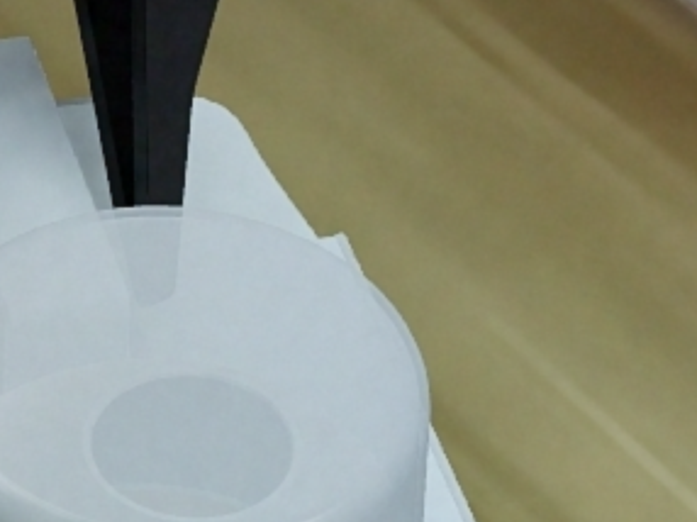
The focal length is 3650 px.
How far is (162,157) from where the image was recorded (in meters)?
0.58

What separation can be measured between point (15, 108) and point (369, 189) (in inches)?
10.81

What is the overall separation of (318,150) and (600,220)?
0.07 metres

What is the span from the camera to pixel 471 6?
929 millimetres

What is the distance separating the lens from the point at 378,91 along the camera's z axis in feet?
2.95

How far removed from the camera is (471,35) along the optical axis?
920 millimetres

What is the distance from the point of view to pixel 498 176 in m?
0.88

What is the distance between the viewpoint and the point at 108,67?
605 mm

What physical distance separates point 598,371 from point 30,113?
25.9 cm

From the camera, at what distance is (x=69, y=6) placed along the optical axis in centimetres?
91.3

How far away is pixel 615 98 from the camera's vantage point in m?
0.91

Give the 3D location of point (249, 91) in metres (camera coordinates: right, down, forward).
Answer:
(-0.024, -0.042, 0.895)

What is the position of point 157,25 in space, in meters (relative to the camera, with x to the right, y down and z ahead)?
(-0.030, -0.037, 0.572)

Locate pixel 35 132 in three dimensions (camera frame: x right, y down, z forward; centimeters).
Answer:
(-5.1, -2.1, 60.1)

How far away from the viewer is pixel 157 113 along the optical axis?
575mm
